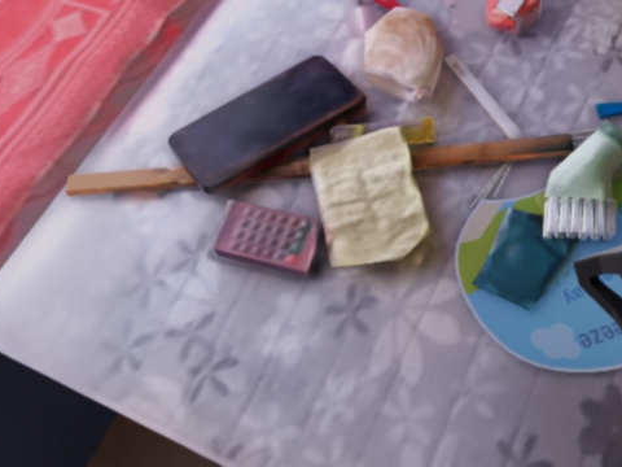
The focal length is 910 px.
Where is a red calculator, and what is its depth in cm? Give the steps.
Location: (263, 243)
Edges: (220, 225), (316, 249)
Apparent size = sqrt((316 - 220)^2 + (249 - 225)^2) = 99 px
Actual size: about 8.3 cm
Distance = focal length * actual size / apparent size = 910 * 8.3 / 99 = 76.3 cm
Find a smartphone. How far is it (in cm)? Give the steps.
Location: (315, 101)
Edges: (185, 168), (348, 79)
Apparent size = sqrt((348 - 185)^2 + (168 - 79)^2) = 186 px
Actual size: about 16.2 cm
Distance = focal length * actual size / apparent size = 910 * 16.2 / 186 = 79.3 cm
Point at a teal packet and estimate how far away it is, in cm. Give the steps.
Location: (524, 278)
Edges: (493, 243), (562, 276)
Apparent size = sqrt((562 - 493)^2 + (276 - 243)^2) = 76 px
Actual size: about 5.7 cm
Distance = focal length * actual size / apparent size = 910 * 5.7 / 76 = 68.2 cm
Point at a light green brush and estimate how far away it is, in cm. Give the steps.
Location: (581, 174)
Edges: (550, 173), (611, 186)
Apparent size = sqrt((611 - 550)^2 + (186 - 173)^2) = 62 px
Actual size: about 4.7 cm
Distance = focal length * actual size / apparent size = 910 * 4.7 / 62 = 69.0 cm
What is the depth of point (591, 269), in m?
0.461
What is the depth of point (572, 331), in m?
0.653
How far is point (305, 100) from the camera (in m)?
0.788
